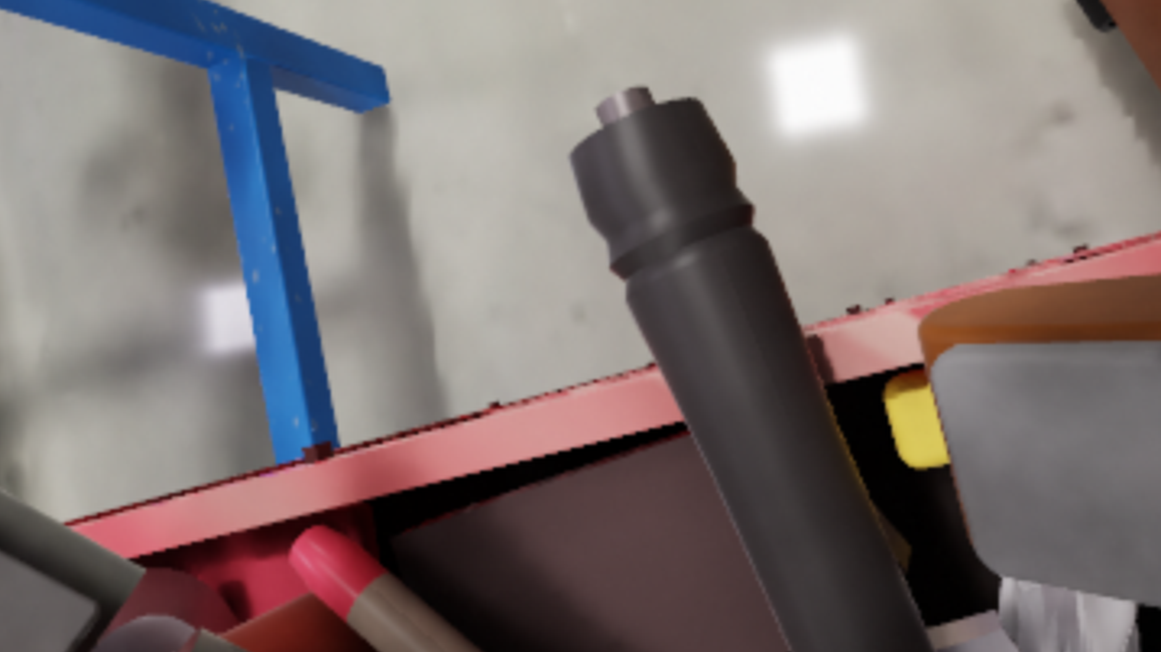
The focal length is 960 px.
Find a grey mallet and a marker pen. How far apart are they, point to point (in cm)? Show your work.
Grey mallet: at (653, 154), depth ≈ 14.4 cm
Marker pen: at (426, 643), depth ≈ 17.4 cm
Offset across the image ≈ 9.7 cm
Depth offset = 17.4 − 14.4 = 3.0 cm
Straight-line distance = √(offset across the image² + depth offset²) = √(9.7² + 3.0²) = 10.2 cm
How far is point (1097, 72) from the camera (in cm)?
80.8
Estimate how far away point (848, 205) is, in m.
0.85
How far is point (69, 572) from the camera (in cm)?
9.5
